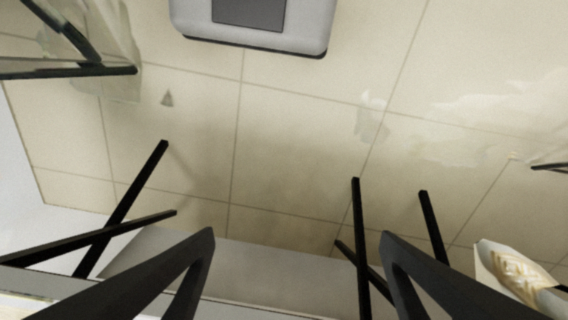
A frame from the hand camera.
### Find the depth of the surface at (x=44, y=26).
78.7 centimetres.

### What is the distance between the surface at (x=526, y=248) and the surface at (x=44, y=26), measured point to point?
241.9 centimetres.

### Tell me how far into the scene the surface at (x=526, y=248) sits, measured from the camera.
109.0 centimetres.

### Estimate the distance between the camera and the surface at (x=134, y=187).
79.6 centimetres.

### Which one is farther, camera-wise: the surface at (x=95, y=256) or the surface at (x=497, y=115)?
The surface at (x=497, y=115).

